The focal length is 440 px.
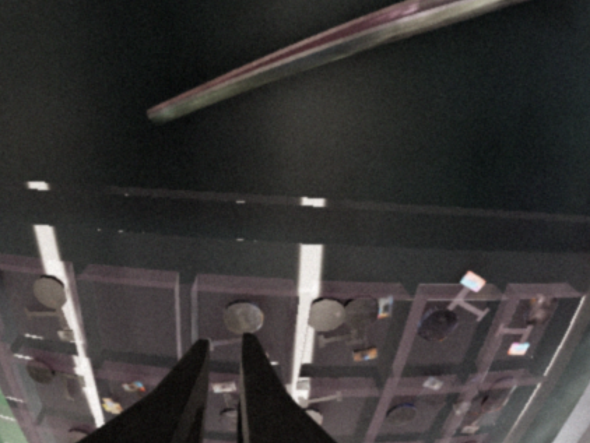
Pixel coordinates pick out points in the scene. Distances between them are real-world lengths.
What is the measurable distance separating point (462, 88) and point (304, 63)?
45 millimetres

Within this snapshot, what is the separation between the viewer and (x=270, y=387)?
0.253 ft

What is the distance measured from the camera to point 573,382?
17.3cm

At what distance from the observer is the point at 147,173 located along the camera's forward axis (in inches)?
4.60

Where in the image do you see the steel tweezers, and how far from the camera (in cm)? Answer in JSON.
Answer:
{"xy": [389, 25], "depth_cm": 9.5}

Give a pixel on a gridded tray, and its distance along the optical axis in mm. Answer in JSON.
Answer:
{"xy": [123, 270], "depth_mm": 115}

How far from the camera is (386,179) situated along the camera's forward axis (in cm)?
12.3

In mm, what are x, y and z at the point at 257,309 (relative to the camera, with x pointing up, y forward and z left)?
(-27, 133, 11)

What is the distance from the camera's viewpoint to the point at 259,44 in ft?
0.342

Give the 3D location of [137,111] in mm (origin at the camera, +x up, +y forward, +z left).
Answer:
(29, 109, 41)

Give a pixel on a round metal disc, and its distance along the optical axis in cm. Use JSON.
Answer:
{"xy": [238, 320], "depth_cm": 13.5}

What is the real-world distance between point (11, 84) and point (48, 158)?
2.5cm

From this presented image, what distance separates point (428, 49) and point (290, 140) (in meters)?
0.045

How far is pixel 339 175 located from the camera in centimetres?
12.1

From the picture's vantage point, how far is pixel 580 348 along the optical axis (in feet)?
0.536

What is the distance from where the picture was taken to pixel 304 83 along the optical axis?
4.31 inches
